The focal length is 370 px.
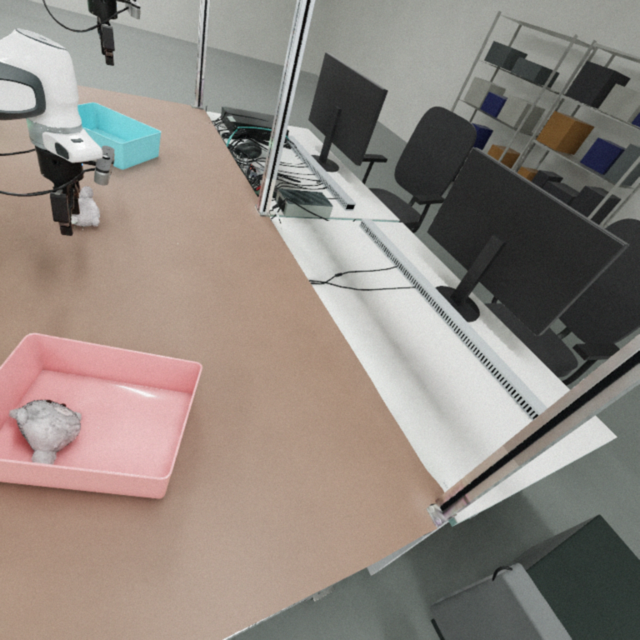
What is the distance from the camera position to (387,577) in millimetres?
1356

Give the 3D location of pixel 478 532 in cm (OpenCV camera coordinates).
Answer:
(67.7, 90.5, 158.6)

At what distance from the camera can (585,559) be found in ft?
3.967

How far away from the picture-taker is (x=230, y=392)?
85.1cm

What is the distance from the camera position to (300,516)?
70.1cm

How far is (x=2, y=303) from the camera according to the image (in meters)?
0.845

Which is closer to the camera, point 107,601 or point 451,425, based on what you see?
point 107,601

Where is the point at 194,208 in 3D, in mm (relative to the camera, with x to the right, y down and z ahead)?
(-463, -411, 1372)

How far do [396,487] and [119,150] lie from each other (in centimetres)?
145.1

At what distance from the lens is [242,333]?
3.259ft

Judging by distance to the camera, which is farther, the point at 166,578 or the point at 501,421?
the point at 501,421

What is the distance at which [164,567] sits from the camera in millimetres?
586

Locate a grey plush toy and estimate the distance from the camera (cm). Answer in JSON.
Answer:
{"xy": [44, 437], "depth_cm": 61.0}

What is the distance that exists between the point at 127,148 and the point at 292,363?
1079mm

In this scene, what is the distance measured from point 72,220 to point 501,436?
1346 mm

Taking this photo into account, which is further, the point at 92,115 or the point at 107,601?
the point at 92,115

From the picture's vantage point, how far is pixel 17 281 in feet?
2.961

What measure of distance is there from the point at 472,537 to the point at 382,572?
45.4 centimetres
